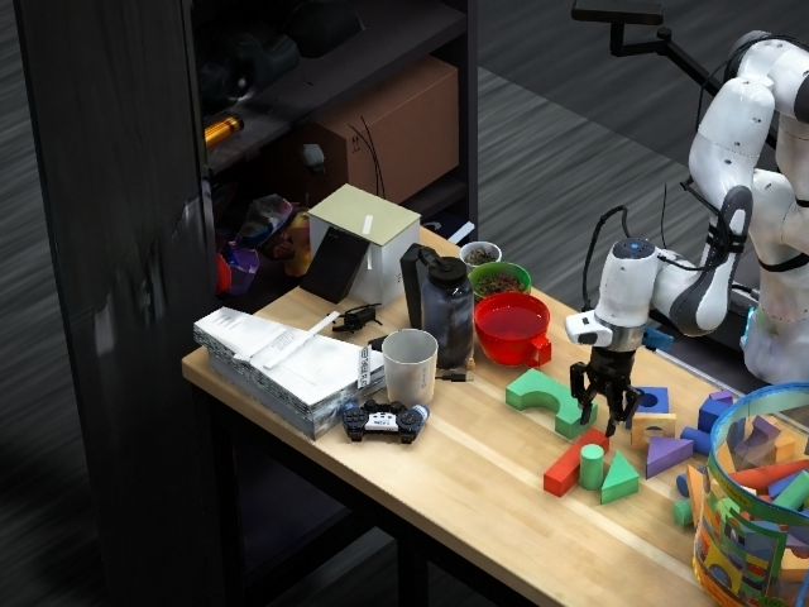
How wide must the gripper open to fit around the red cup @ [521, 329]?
Close to 13 centimeters.
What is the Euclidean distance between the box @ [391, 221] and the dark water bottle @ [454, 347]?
The distance is about 30 centimeters.
